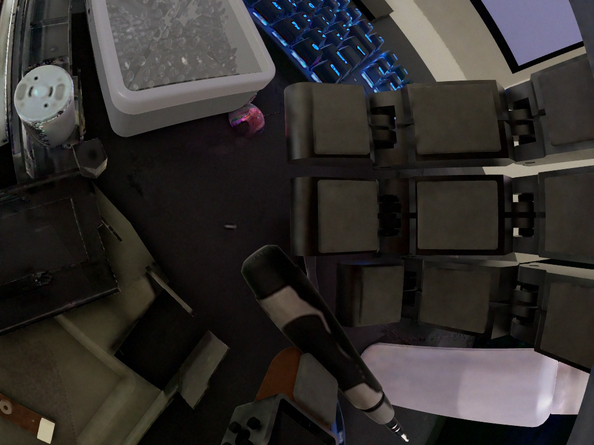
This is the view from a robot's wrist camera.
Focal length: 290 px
Query: What distance separates the glossy pink rounded knob @ (250, 124) from the camera?
A. 18 centimetres
B. 30 centimetres
Result: A. 18 centimetres
Query: Has the translucent white bottle @ (457, 386) got more than 6 centimetres of space between it and the camera?
A. Yes
B. No
Result: A. Yes
Query: Now find how far point (370, 45) is from the translucent plastic case @ (219, 32).
A. 17 centimetres
B. 43 centimetres
C. 10 centimetres
D. 27 centimetres
Result: A. 17 centimetres
